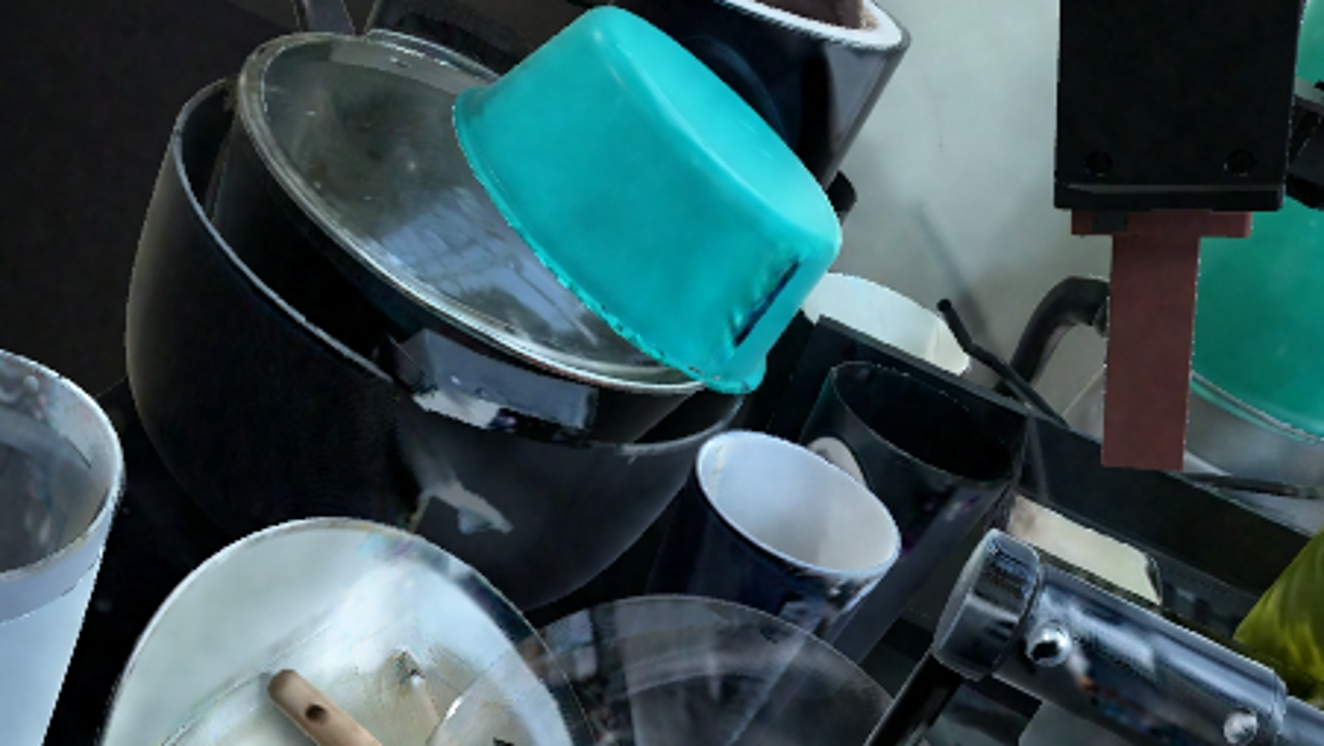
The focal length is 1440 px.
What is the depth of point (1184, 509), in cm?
58.0
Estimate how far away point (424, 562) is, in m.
0.52
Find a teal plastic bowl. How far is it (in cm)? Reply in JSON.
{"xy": [629, 127], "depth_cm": 52.1}
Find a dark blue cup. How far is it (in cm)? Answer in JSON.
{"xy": [802, 538], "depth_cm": 56.9}
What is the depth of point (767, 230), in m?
0.53
